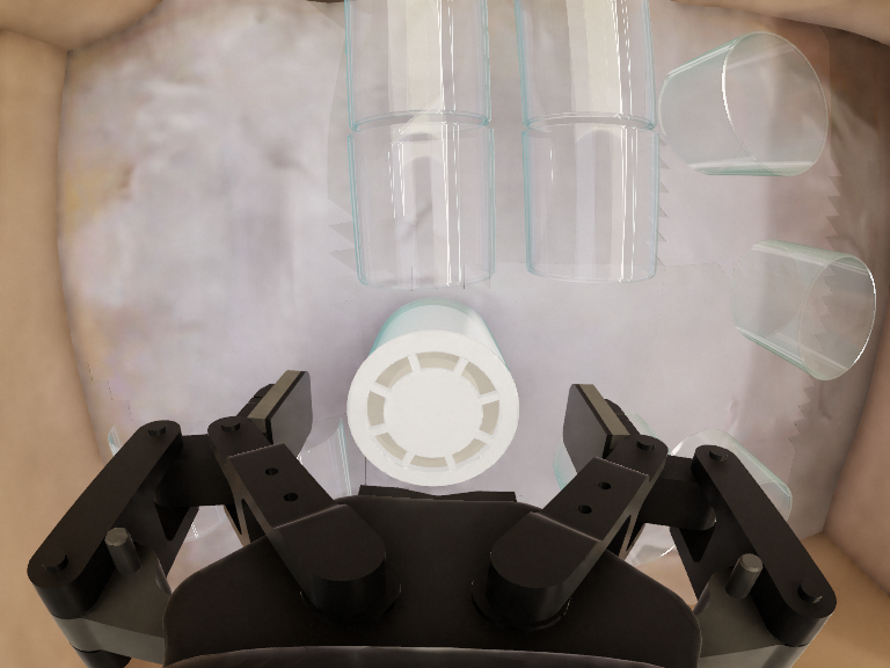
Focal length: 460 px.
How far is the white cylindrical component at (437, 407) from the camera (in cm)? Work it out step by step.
Physical size ≈ 5.6 cm
Endpoints: (347, 407), (518, 407)
Apparent size = 518 - 347 = 171 px
Depth = focal length · physical size / apparent size = 460 · 5.6 / 171 = 15.1 cm
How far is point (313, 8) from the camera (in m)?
0.163
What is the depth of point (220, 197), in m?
0.197
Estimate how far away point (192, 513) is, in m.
0.099
